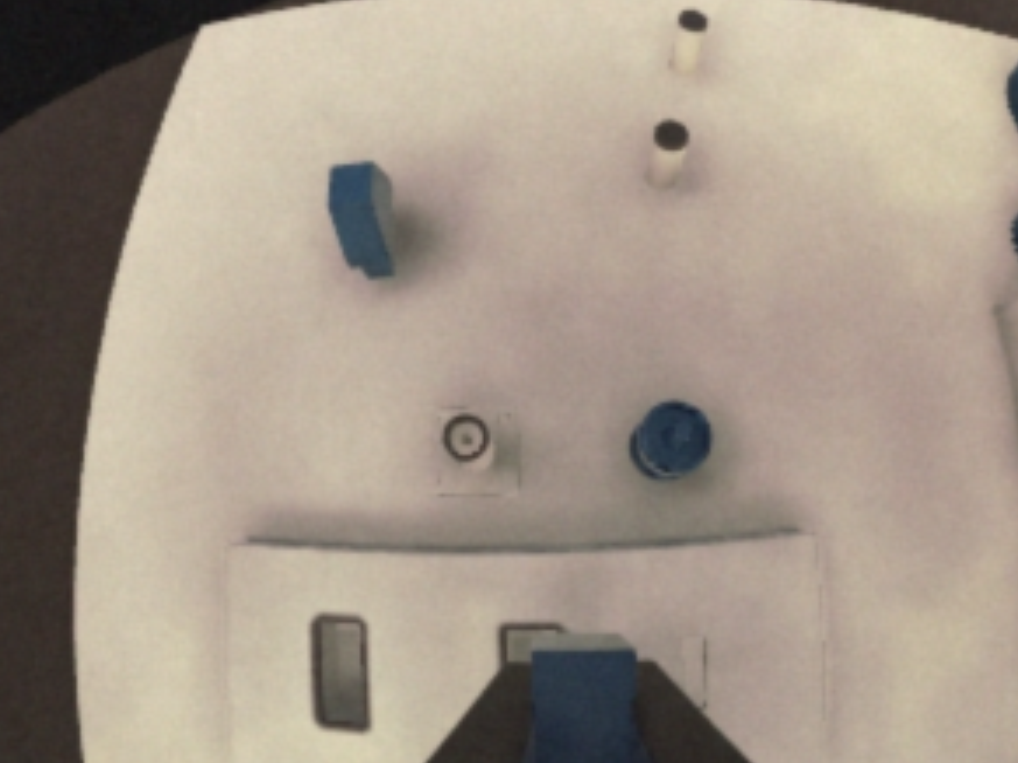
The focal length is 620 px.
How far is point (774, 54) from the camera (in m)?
0.161
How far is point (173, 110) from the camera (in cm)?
15.6
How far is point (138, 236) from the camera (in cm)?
14.0
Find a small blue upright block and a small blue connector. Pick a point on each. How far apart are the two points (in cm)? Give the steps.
Small blue upright block: pixel (358, 222), depth ≈ 11.6 cm
Small blue connector: pixel (662, 432), depth ≈ 11.0 cm
Gap across the image ≈ 7.0 cm
Depth gap = 11.6 - 11.0 = 0.6 cm
Straight-line distance = sqrt(gap across the image^2 + depth gap^2) = sqrt(7.0^2 + 0.6^2) = 7.0 cm
